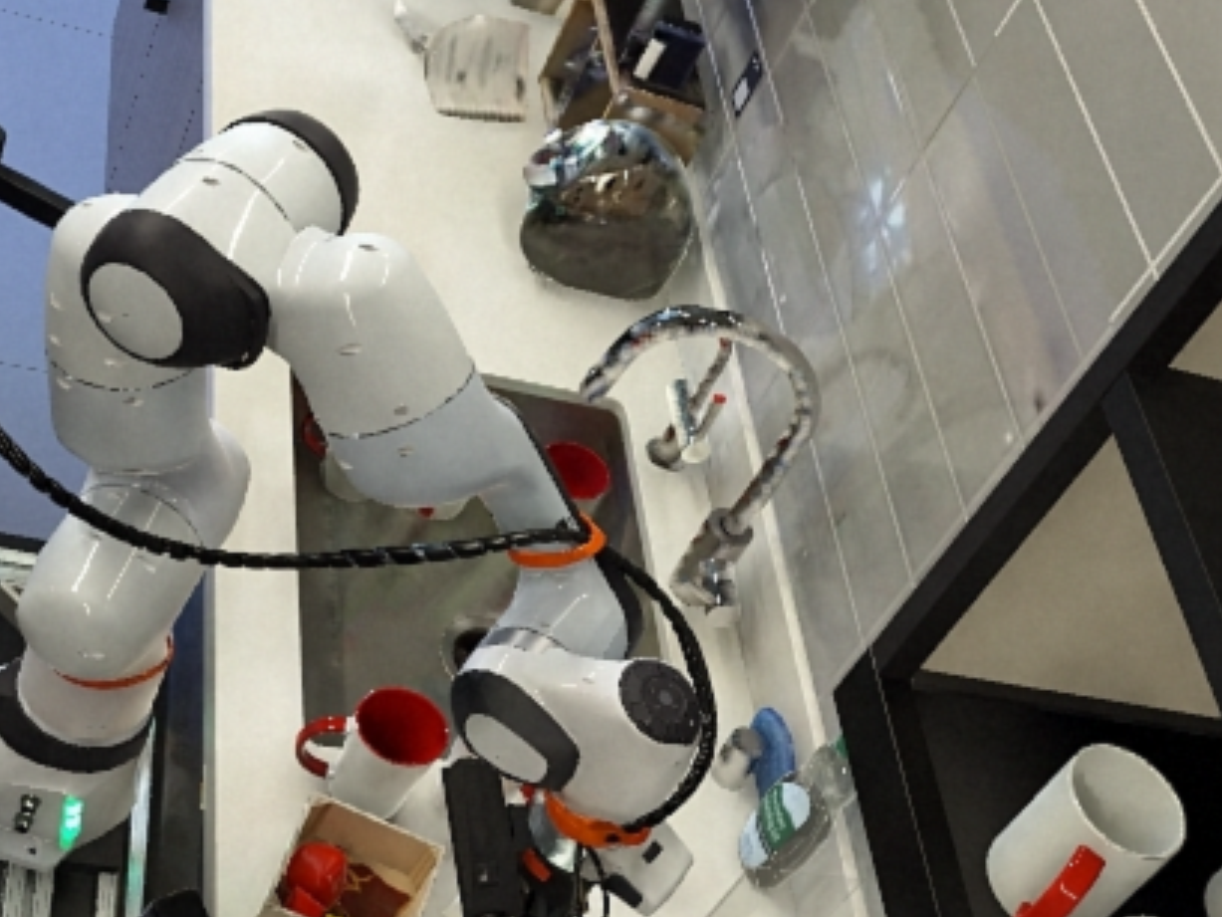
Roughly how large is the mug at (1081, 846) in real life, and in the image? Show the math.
Actual span ≈ 12.7 cm
Edge pixels: (1013, 916), (1158, 770)
Apparent span = sqrt((1158 - 1013)^2 + (916 - 770)^2) = 206 px
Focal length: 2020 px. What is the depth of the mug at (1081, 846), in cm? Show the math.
Depth = focal length * actual span / apparent span = 2020 * 12.7 / 206 = 124.5 cm
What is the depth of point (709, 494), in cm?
238.8
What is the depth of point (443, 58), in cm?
272.7
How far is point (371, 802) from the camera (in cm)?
185.8
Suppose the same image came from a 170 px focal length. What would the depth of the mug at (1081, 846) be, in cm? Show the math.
Depth = focal length * actual span / apparent span = 170 * 12.7 / 206 = 10.5 cm
